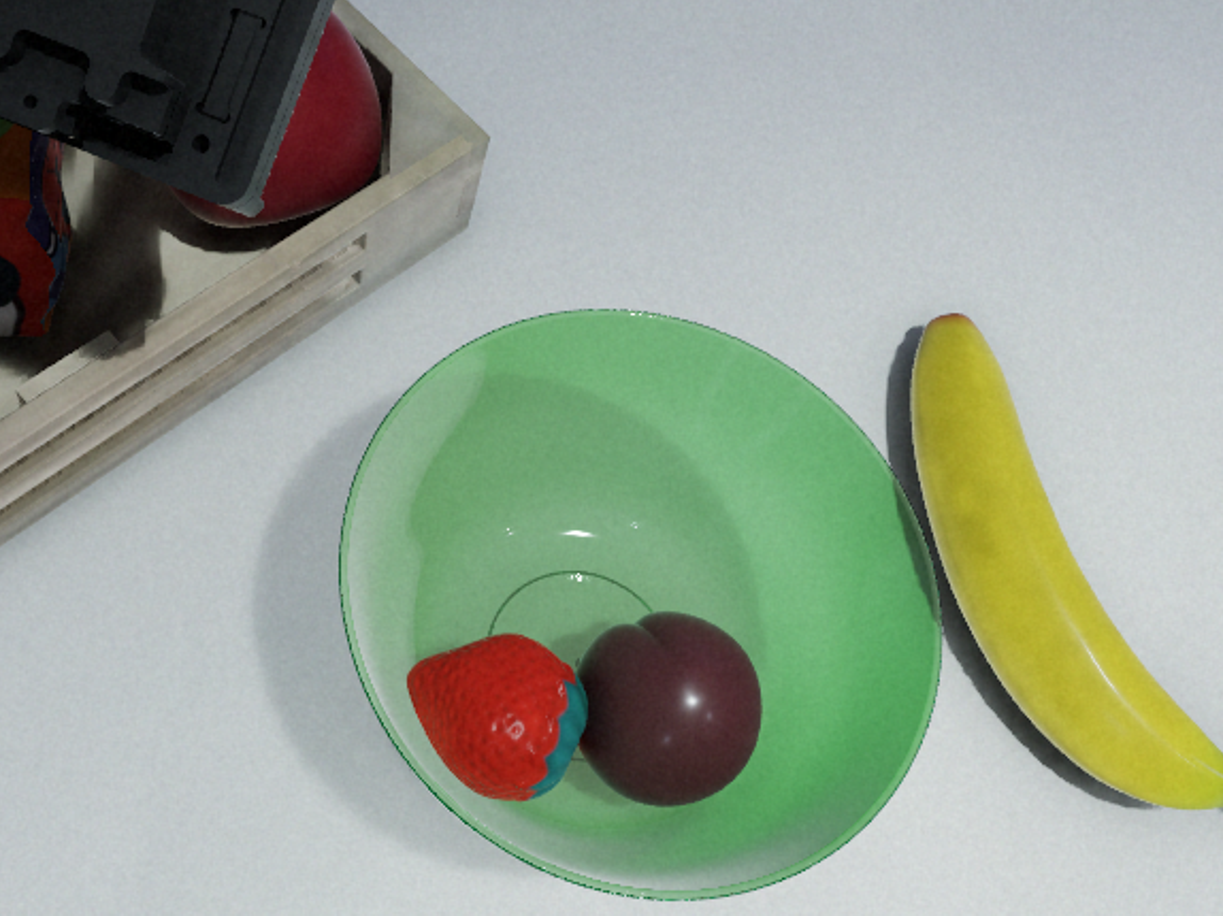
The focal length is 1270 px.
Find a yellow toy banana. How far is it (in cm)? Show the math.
Location: (1019, 552)
Edge pixels: (912, 389), (1193, 809)
Span in pixels = √((1193 − 912)² + (809 − 389)²) = 505 px
Physical span ≈ 14.9 cm
Depth = focal length × physical span ÷ span in pixels = 1270 × 14.9 ÷ 505 = 37.5 cm
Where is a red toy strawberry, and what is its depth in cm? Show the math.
Location: (512, 753)
Edge pixels: (471, 643), (545, 792)
Span in pixels = √((545 − 471)² + (792 − 643)²) = 166 px
Physical span ≈ 4.3 cm
Depth = focal length × physical span ÷ span in pixels = 1270 × 4.3 ÷ 166 = 32.9 cm
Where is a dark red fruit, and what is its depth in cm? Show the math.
Location: (670, 706)
Edge pixels: (666, 611), (672, 806)
Span in pixels = √((672 − 666)² + (806 − 611)²) = 195 px
Physical span ≈ 5.2 cm
Depth = focal length × physical span ÷ span in pixels = 1270 × 5.2 ÷ 195 = 33.9 cm
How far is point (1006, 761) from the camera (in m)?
0.394
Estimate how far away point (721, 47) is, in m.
0.516
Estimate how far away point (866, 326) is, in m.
0.462
